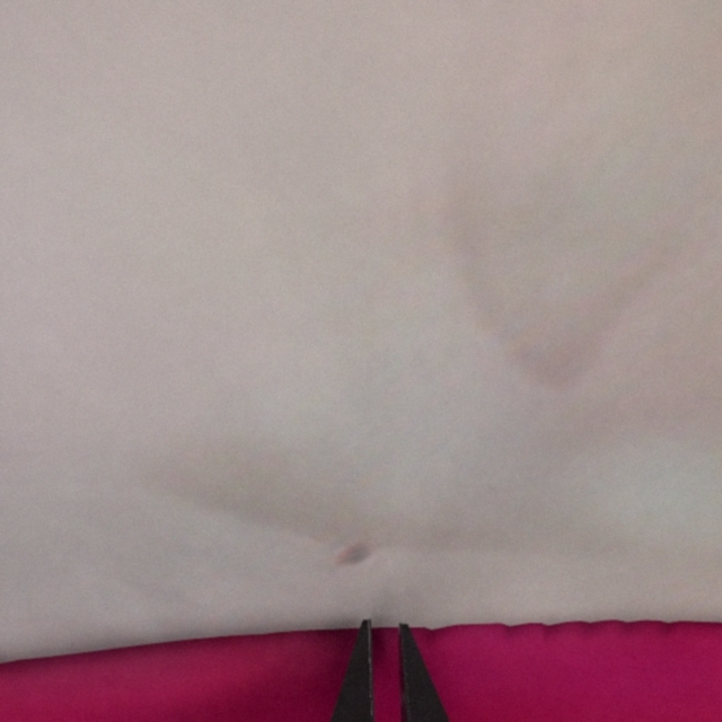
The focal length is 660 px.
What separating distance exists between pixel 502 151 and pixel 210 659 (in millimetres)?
100

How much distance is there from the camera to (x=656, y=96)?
0.234 feet

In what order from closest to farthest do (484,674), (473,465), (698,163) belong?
(698,163), (473,465), (484,674)

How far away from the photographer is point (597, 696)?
13.0 cm

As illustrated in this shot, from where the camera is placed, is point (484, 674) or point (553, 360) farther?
point (484, 674)

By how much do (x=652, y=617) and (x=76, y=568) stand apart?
109 millimetres

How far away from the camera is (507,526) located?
0.364 ft

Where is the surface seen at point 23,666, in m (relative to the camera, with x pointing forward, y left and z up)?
(0.121, 0.062, -0.056)

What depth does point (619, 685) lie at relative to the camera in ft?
0.428

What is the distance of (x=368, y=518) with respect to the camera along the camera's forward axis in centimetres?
10.7

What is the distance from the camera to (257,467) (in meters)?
0.099

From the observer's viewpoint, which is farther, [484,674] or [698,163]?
[484,674]

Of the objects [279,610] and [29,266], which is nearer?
[29,266]

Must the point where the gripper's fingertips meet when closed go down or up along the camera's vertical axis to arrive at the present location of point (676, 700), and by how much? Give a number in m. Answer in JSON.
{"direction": "down", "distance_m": 0.019}

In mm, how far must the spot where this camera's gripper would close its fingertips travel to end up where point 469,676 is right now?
21

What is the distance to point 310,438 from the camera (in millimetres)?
96

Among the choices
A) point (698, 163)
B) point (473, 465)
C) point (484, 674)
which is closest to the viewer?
point (698, 163)

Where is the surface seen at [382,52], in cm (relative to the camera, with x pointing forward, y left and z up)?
(6.7, -0.2, 3.2)

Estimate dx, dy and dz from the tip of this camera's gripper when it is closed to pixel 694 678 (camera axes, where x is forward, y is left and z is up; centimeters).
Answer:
(0.9, -6.2, -1.5)

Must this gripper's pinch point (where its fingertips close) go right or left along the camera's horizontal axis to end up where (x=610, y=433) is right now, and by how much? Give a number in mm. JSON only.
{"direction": "right", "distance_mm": 34}

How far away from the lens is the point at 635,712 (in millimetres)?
133

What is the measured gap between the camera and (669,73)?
0.070 m

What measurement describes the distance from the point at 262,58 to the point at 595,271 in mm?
47

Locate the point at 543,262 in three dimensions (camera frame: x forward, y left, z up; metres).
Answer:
(0.082, -0.023, 0.012)

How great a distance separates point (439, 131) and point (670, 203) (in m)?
0.030

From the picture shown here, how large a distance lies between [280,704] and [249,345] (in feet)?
0.241

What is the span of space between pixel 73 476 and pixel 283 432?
0.105ft
